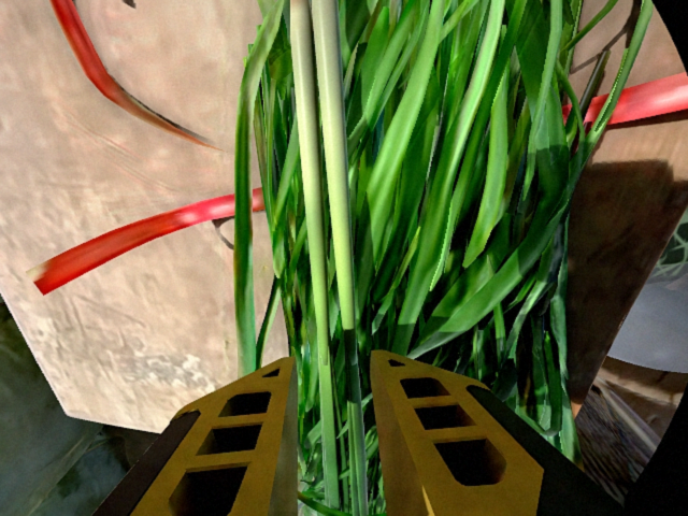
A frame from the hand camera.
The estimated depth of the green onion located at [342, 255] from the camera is 0.096m.
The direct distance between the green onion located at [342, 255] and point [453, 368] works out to 0.106m.
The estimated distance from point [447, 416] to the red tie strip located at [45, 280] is 0.144m.
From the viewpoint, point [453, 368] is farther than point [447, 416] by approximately 0.090m.
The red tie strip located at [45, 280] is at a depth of 0.102m.
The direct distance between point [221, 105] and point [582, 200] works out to 0.179m.
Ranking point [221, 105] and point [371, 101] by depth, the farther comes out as point [221, 105].
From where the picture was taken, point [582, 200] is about 0.130m away.
